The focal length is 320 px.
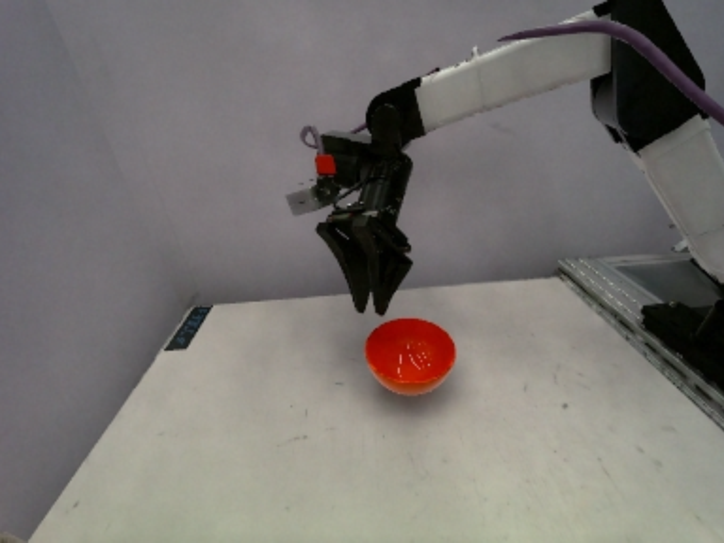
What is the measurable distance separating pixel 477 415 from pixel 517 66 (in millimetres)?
381

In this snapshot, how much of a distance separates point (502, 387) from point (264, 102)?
530 mm

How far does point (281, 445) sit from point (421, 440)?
0.156 meters

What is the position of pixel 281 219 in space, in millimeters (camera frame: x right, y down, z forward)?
(-143, -94, 589)

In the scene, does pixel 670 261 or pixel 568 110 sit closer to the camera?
pixel 568 110

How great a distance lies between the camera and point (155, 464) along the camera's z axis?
1.163 ft

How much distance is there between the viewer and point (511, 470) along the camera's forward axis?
31.6 cm

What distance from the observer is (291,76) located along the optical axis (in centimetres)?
47.5

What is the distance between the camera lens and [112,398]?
46.4 cm

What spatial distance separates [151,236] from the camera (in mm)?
594

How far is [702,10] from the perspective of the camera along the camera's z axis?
44.8 cm

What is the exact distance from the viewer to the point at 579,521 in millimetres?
274

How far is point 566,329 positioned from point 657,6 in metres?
0.398

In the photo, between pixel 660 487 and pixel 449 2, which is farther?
pixel 449 2

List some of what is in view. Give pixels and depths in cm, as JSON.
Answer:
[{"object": "red bowl", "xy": [430, 351], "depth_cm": 43.1}]

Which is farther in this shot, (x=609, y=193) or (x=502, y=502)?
(x=609, y=193)

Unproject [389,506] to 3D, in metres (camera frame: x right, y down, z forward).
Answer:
(0.027, 0.222, 0.300)

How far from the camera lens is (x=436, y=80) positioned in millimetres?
332
